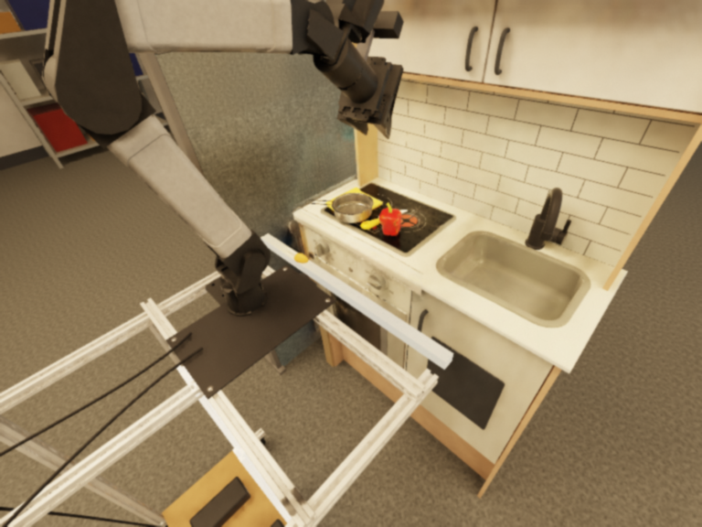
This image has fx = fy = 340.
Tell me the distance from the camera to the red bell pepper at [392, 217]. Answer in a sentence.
Seen from the camera, the red bell pepper at [392, 217] lies at a depth of 71.3 centimeters.
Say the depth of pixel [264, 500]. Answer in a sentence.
Pixel [264, 500] appears at a camera distance of 89.7 centimeters.
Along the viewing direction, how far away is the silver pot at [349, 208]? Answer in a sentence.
From the lens, the silver pot at [349, 208] is about 83.5 centimeters away.
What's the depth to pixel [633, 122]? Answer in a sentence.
The distance from the camera to pixel [633, 122] is 51.3 centimeters.
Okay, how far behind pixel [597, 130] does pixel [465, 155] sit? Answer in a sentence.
The additional distance from the camera to pixel [465, 155], beyond pixel [597, 130], is 19.1 centimeters.
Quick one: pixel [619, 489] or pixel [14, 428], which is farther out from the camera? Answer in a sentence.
Of the two, pixel [14, 428] and pixel [619, 489], the farther is pixel [619, 489].
